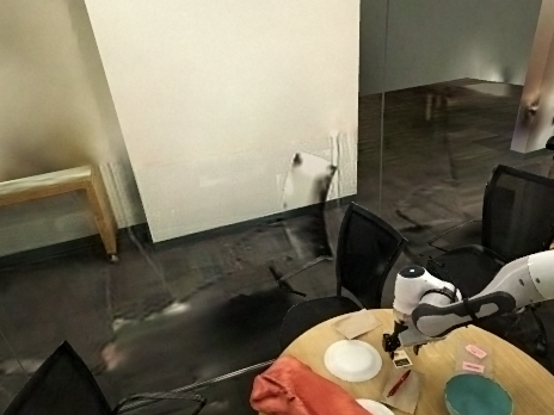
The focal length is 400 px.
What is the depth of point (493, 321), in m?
2.448
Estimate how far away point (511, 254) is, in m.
2.252
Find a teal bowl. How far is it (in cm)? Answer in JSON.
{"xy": [488, 407], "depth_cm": 114.9}
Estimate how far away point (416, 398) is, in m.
1.201
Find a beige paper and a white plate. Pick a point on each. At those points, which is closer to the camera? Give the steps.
Beige paper: at (346, 326), depth: about 149.7 cm
White plate: at (340, 363), depth: about 133.7 cm
Comparison: 133.7 < 149.7
Answer: white plate
